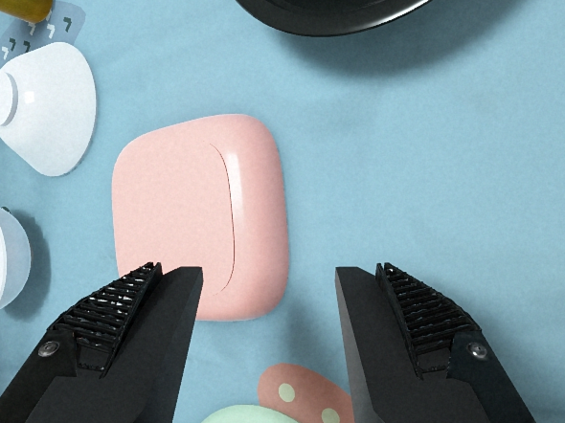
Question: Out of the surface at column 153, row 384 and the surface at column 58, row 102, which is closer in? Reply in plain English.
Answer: the surface at column 153, row 384

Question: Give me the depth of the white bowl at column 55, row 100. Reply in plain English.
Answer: 31.1cm from the camera.

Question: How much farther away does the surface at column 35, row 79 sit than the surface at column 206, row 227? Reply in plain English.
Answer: Roughly 7.1cm farther from the camera.

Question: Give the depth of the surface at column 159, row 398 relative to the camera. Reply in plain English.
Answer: Looks like 11.2cm.

